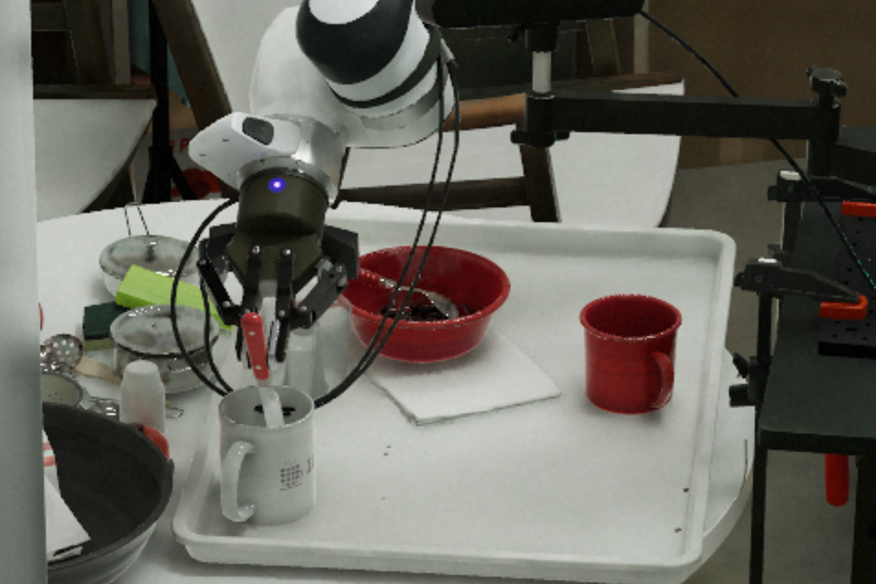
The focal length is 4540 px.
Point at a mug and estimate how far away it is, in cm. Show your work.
Pixel: (263, 494)
Opposite edges: (220, 457), (313, 454)
Apparent size = sqrt((313 - 220)^2 + (457 - 454)^2) = 93 px
Actual size ≈ 7.9 cm
Distance = focal length * actual size / apparent size = 4540 * 7.9 / 93 = 385.7 cm
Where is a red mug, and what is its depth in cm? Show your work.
Pixel: (619, 346)
Opposite edges: (584, 354), (675, 354)
Apparent size = 675 - 584 = 91 px
Actual size ≈ 8.1 cm
Distance = focal length * actual size / apparent size = 4540 * 8.1 / 91 = 404.1 cm
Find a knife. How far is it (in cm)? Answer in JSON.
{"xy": [256, 348], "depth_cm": 376.7}
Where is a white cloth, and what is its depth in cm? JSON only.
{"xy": [428, 384], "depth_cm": 410.1}
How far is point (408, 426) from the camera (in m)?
4.038
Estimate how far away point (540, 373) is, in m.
4.121
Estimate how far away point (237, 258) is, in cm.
383.9
